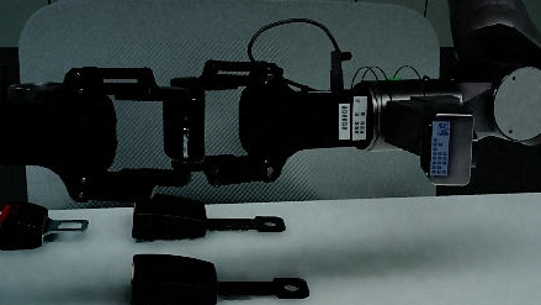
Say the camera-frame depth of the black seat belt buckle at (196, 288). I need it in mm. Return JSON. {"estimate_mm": 602}
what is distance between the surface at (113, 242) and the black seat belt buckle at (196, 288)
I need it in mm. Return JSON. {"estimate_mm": 145}
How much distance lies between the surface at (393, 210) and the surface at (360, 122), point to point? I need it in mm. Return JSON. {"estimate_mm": 271}
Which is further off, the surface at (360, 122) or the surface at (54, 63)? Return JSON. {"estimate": "surface at (54, 63)"}
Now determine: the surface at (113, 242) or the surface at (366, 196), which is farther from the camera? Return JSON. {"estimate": "surface at (366, 196)"}
